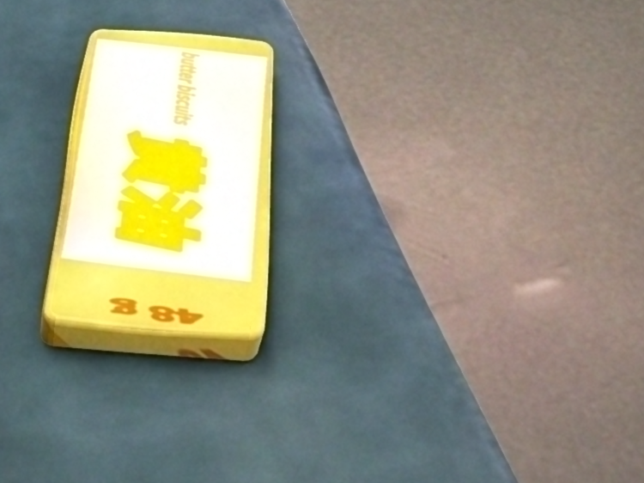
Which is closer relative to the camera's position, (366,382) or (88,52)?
(366,382)

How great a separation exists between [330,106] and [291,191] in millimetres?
50

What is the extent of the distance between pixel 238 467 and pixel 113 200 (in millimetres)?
112

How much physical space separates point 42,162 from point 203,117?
0.216ft

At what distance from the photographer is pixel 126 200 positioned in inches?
23.08

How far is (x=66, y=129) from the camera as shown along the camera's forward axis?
2.058ft

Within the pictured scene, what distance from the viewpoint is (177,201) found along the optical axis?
0.589 m

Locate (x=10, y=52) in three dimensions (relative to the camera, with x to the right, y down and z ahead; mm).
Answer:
(-129, -78, 648)

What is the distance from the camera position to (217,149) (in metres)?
0.608

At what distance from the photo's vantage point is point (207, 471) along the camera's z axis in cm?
54.4

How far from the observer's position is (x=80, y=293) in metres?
0.558

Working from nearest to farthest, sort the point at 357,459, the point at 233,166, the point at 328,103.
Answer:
the point at 357,459 < the point at 233,166 < the point at 328,103

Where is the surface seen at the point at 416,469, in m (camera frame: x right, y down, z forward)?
(0.033, 0.080, 0.556)

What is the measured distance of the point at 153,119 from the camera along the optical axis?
61.2cm

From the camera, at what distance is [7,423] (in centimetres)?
54.3

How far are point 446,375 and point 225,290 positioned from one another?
0.288ft

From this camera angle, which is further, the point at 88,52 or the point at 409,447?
the point at 88,52

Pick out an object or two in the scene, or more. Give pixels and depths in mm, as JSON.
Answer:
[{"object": "yellow box", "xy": [155, 184], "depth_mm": 593}]
